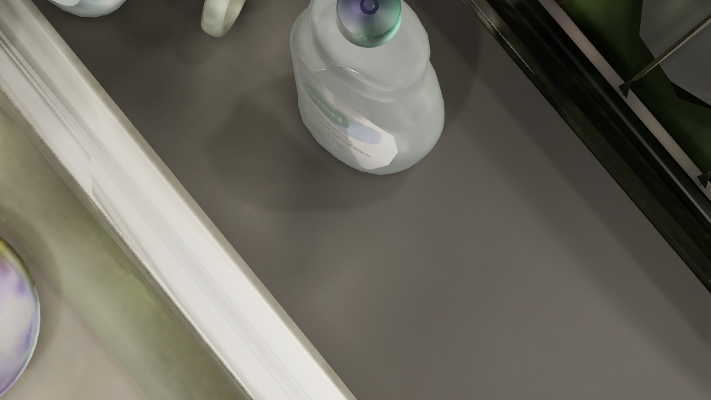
Seen from the camera, the surface at (637, 360) lies at a depth of 1.47 meters.
Seen from the camera, the clear bottle at (384, 100) lies at a depth of 1.34 meters.
The estimated depth of the surface at (62, 162) from the camera is 1.48 meters.
The depth of the surface at (330, 267) is 1.47 meters.
From where the picture was taken, the surface at (426, 253) is about 1.48 meters away.
Looking through the camera, the surface at (605, 324) is about 1.47 meters away.
The surface at (126, 237) appears at a camera distance of 1.47 meters.
The surface at (325, 179) lies at roughly 1.48 meters from the camera.
